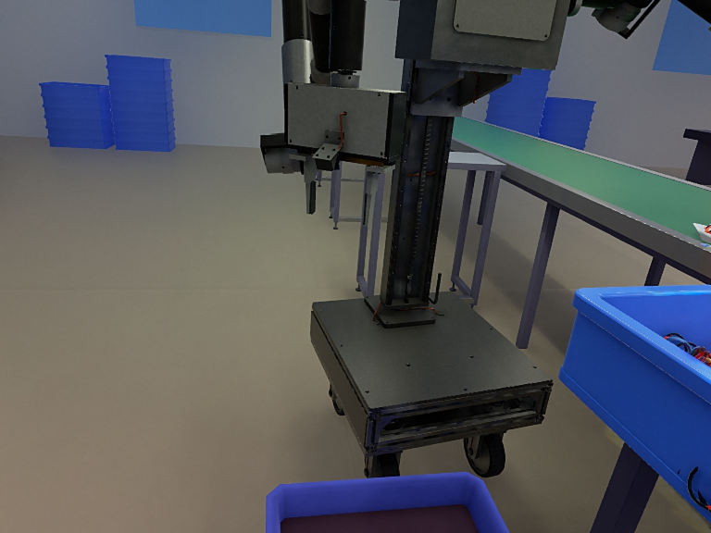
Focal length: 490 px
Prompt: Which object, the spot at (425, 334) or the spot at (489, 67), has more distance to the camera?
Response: The spot at (425, 334).

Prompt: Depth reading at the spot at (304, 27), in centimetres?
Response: 90.0 cm.

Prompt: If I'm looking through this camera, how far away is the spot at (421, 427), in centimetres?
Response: 119.3 cm.

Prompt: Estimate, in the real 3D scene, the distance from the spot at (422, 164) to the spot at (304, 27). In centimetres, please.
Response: 52.5 cm.

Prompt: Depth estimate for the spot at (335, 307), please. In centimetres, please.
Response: 153.4 cm.

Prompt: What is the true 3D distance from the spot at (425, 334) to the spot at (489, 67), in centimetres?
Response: 73.4 cm.

